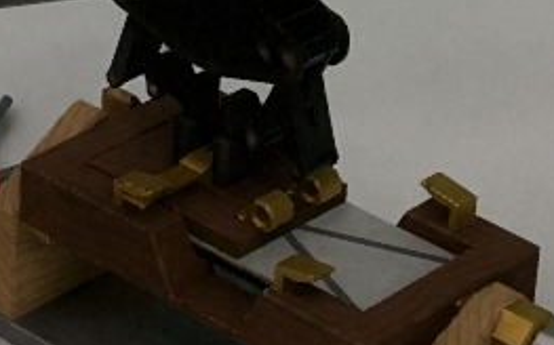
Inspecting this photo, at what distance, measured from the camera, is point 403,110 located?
124.6 cm

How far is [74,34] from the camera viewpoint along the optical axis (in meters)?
1.288

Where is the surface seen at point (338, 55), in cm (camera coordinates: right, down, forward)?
(2.0, -3.9, 99.6)

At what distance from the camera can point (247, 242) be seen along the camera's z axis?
100.8 centimetres

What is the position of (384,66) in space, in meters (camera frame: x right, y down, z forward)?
(0.045, -0.045, 1.277)

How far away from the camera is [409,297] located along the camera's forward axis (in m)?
0.981

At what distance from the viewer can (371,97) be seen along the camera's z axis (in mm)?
1253

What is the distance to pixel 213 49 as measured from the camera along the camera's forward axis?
1.004 metres

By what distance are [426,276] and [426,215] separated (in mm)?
38

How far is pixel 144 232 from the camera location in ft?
3.311

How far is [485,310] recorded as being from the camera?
3.206 ft

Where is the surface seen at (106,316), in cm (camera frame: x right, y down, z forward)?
(-6.2, 5.2, 108.4)

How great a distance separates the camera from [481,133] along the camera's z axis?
1232 mm
